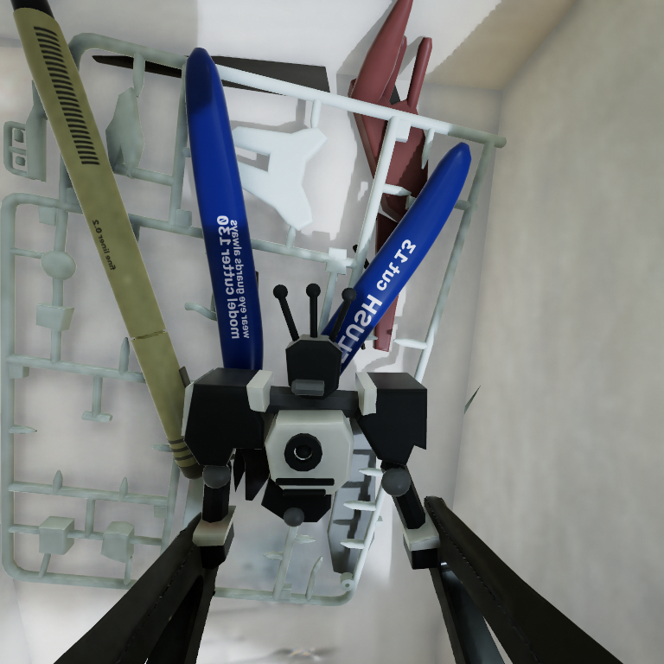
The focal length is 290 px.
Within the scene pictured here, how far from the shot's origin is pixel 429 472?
130 millimetres

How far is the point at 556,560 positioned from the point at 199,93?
0.517 ft

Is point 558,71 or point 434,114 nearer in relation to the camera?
point 558,71

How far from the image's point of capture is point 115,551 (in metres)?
0.106

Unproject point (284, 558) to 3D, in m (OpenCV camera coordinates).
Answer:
(-0.019, 0.090, 0.114)

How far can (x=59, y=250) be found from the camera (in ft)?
0.286

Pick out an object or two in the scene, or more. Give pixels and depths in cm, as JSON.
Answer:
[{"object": "olive pen", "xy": [106, 197], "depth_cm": 7.6}, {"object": "white parts runner", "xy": [54, 527], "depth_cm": 10.3}, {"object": "blue nippers", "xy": [207, 138], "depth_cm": 7.6}]

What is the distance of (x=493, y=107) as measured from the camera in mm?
101

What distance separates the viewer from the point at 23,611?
114mm

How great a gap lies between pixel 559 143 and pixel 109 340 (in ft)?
0.501

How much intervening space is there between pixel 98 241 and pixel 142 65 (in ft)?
0.167

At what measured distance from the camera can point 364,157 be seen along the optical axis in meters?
0.100

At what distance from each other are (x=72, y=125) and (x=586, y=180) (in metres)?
0.127

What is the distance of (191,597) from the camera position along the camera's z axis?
0.240ft

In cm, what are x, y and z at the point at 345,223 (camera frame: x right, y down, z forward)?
(0.5, -3.9, 10.4)

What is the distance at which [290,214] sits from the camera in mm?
89

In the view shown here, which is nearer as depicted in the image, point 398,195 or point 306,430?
point 306,430
